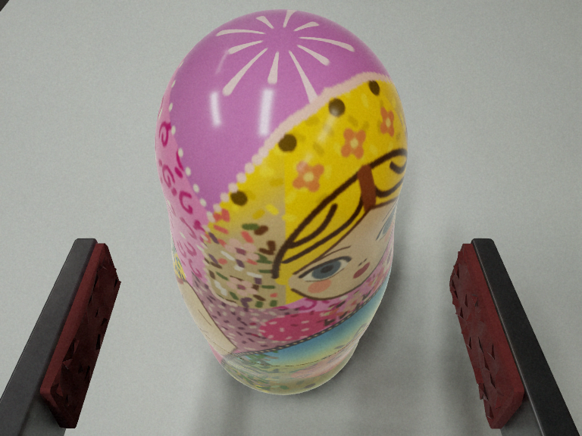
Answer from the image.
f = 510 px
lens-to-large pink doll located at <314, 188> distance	10.5 cm
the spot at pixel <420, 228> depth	28.3 cm
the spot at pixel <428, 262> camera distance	27.2 cm
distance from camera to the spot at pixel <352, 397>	23.5 cm
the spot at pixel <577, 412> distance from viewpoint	23.2 cm
